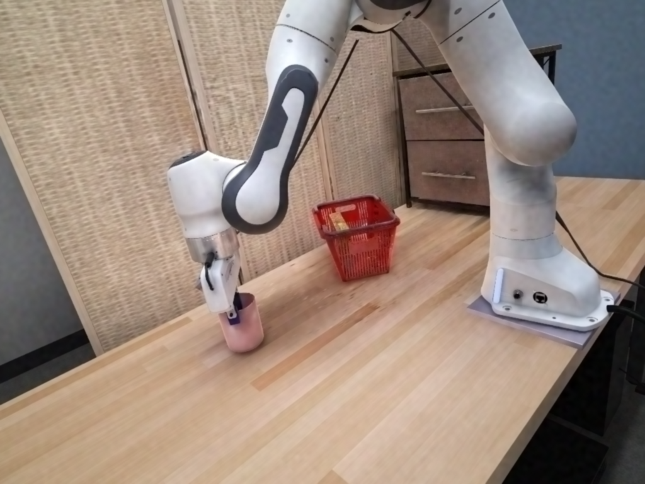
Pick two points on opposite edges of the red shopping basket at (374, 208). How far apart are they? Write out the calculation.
Physical size ≈ 17.1 cm
Edges: (326, 243), (396, 229)
Apparent size = sqrt((396 - 326)^2 + (243 - 229)^2) = 71 px
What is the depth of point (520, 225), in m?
0.705
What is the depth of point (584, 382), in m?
1.311
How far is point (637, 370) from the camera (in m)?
1.491
